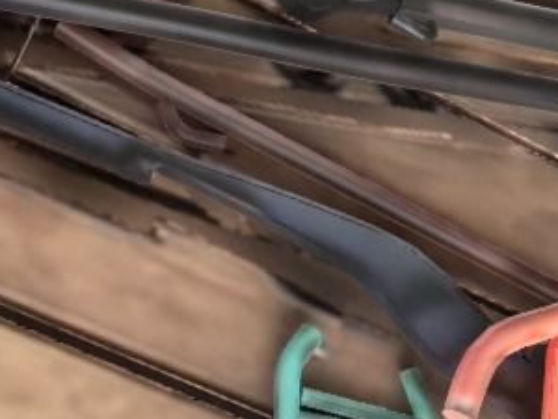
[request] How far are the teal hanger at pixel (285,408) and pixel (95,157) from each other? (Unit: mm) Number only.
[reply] 69
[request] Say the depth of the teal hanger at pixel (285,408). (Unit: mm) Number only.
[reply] 224
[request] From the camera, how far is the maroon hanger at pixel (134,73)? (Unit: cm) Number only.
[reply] 24
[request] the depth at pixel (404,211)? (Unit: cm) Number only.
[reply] 25
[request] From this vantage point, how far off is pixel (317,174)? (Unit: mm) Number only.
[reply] 247
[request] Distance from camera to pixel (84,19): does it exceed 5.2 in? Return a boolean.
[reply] true
